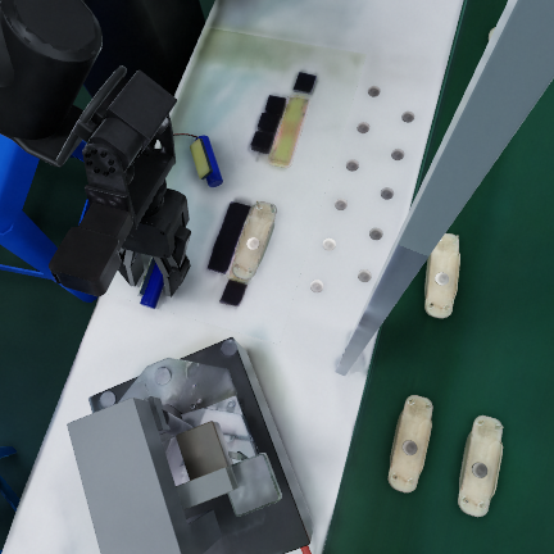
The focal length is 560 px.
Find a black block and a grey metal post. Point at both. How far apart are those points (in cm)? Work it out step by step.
Black block: at (235, 210), depth ≈ 67.9 cm
Grey metal post: at (493, 90), depth ≈ 11.4 cm
Difference across the image ≈ 6.8 cm
Depth difference = 67.9 − 11.4 = 56.5 cm
Total distance = √(difference across the image² + depth difference²) = √(6.8² + 56.5²) = 56.9 cm
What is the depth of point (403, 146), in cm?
67.2
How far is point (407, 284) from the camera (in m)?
0.244
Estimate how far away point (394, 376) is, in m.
0.609
